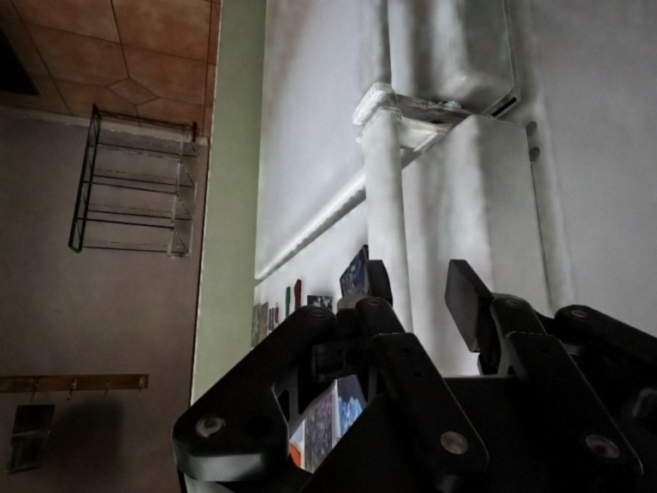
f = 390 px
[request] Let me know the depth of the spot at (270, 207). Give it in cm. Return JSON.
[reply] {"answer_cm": 75.9}
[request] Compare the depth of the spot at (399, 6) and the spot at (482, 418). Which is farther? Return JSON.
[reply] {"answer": "spot at (399, 6)"}
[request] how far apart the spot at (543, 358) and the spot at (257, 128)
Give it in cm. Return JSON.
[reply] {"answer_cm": 110.5}
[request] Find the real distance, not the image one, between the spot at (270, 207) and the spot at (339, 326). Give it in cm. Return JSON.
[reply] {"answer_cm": 65.6}
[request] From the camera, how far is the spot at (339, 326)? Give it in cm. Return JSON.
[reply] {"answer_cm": 12.1}
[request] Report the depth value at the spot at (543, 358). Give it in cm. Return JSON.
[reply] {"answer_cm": 9.0}
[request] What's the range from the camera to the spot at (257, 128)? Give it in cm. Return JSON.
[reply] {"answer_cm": 110.3}
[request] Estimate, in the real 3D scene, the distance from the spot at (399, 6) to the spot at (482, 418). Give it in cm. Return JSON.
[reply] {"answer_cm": 29.6}
